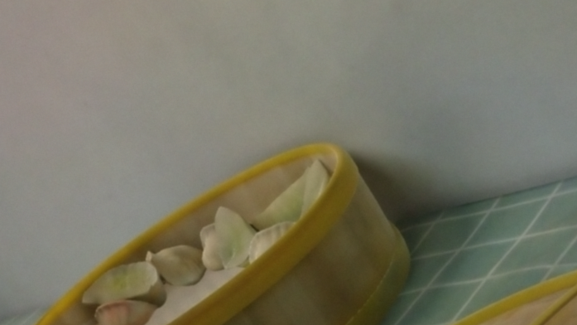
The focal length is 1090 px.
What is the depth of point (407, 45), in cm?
65.2
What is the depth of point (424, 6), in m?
0.628
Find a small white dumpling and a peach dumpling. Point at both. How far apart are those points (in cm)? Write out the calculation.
Small white dumpling: pixel (176, 267), depth ≈ 77.4 cm
Peach dumpling: pixel (114, 316), depth ≈ 75.1 cm
Difference across the image ≈ 5.2 cm
Depth difference = 77.4 - 75.1 = 2.3 cm
Total distance = √(difference across the image² + depth difference²) = √(5.2² + 2.3²) = 5.7 cm
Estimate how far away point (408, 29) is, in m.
0.644
